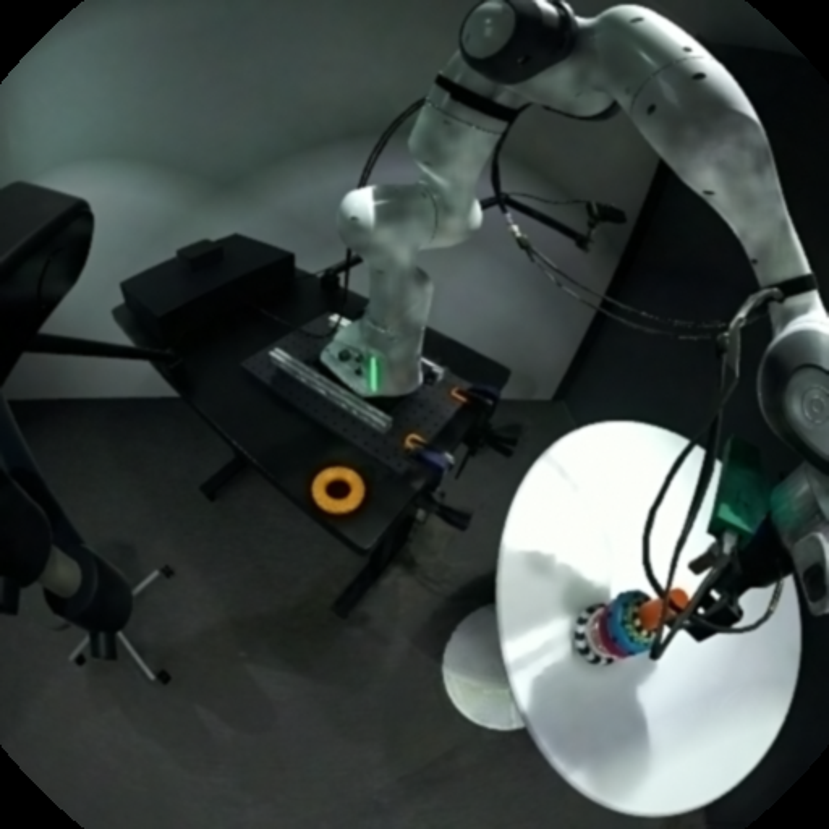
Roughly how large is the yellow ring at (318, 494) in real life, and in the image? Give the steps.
Physical size ≈ 8.6 cm
Edges: (312, 489), (364, 489)
Size in the image = 364 - 312 = 52 px
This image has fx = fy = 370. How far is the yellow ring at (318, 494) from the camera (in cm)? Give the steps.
Depth = focal length · physical size / size in the image = 370 · 8.6 / 52 = 61.2 cm
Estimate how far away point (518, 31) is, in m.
0.17
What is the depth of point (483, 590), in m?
1.53
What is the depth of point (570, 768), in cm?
30.8
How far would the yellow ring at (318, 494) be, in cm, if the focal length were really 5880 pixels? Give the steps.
Depth = focal length · physical size / size in the image = 5880 · 8.6 / 52 = 972.5 cm
